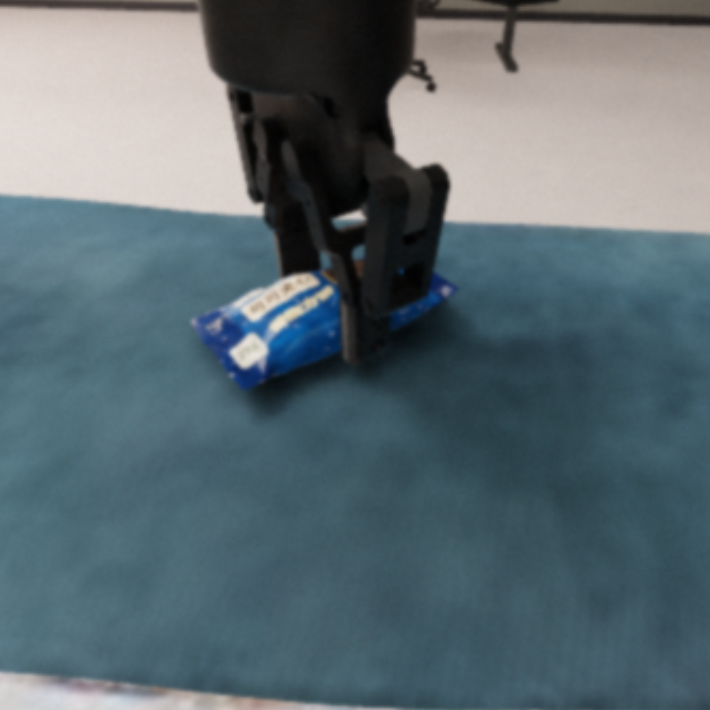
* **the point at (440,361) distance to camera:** 26 centimeters
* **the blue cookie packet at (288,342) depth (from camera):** 24 centimeters
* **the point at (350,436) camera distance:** 23 centimeters
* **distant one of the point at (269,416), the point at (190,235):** the point at (190,235)
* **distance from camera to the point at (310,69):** 16 centimeters
